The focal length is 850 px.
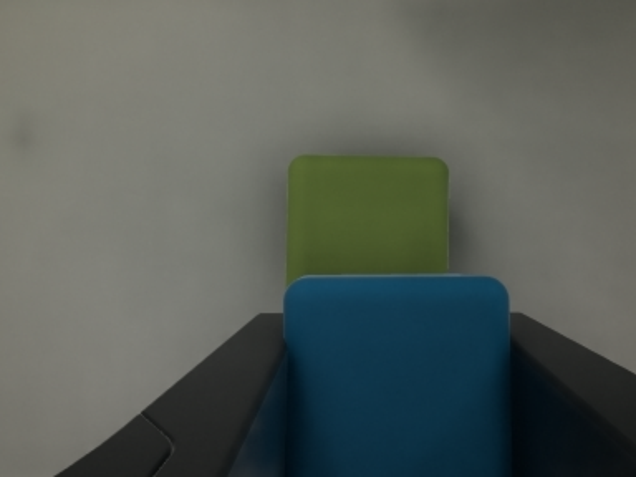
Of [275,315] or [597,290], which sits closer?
[275,315]

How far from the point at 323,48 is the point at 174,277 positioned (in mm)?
53

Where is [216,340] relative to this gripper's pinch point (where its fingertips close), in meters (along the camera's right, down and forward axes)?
(-0.027, 0.005, 0.051)

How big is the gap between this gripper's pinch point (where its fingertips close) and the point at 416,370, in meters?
0.017

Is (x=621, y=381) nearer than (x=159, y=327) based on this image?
Yes

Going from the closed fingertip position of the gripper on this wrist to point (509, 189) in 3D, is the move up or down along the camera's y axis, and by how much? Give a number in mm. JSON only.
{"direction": "up", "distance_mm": 24}

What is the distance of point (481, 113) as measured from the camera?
0.165 m

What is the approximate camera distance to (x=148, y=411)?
0.257ft

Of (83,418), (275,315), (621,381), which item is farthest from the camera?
(83,418)

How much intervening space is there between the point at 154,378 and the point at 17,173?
0.048 metres

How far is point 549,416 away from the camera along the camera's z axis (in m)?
0.088

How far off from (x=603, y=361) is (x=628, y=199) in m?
0.082

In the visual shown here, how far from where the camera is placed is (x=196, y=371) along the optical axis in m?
0.088

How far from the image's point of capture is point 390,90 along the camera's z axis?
0.165 metres

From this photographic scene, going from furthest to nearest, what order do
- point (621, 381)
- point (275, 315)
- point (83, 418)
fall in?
1. point (83, 418)
2. point (275, 315)
3. point (621, 381)

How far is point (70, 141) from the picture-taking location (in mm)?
165

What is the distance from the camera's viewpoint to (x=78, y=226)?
0.164 meters

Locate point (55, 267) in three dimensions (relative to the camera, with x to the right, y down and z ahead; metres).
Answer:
(-0.051, 0.006, 0.164)

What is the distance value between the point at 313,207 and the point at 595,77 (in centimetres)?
6.6

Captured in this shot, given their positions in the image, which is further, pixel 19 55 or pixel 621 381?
pixel 19 55

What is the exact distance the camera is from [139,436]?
0.073 metres

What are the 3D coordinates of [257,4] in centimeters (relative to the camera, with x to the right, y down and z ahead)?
(-1.2, -4.6, 16.5)

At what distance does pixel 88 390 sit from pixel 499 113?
9.6cm

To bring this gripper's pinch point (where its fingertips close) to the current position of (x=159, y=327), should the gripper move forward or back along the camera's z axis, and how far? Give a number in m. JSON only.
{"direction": "forward", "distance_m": 0.051}

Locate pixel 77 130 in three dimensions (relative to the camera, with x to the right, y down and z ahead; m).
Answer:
(-0.047, -0.021, 0.165)

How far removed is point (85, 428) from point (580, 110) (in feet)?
0.373

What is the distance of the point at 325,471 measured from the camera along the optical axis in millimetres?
97
